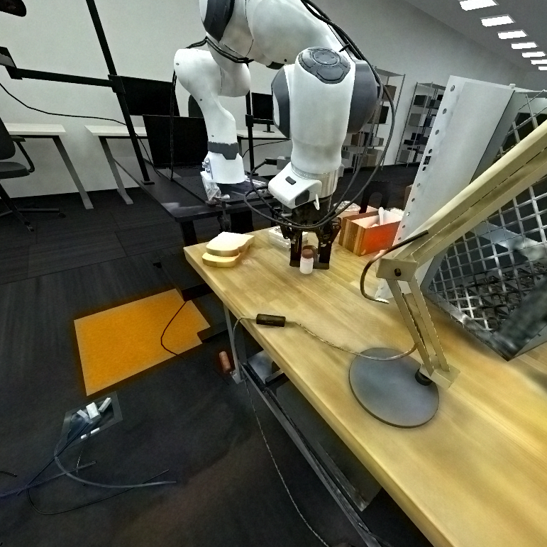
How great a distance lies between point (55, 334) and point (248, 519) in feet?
4.669

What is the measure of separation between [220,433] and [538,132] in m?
1.181

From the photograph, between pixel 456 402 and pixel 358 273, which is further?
pixel 358 273

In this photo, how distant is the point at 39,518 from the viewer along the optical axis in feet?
2.557

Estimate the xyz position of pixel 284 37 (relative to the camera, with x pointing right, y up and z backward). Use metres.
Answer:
(0.038, 0.438, -0.526)

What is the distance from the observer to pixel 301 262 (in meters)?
0.648

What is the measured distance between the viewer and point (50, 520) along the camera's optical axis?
0.771 metres

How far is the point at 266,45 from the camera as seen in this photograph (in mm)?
550

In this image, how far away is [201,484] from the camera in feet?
2.626

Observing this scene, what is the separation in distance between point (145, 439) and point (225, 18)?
1.333 m

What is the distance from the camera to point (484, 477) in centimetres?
23.3

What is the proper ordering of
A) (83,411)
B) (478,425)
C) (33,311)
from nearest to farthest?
(478,425), (83,411), (33,311)

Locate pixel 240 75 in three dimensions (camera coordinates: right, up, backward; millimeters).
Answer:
(-82, 637, -926)

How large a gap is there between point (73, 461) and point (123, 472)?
198 mm

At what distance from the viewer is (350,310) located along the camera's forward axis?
523mm

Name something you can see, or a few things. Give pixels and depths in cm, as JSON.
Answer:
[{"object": "lamp cable", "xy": [276, 318], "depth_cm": 48.5}, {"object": "desk lamp", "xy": [373, 383], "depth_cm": 34.8}]

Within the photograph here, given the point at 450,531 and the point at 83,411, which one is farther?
the point at 83,411

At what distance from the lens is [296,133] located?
0.389 m
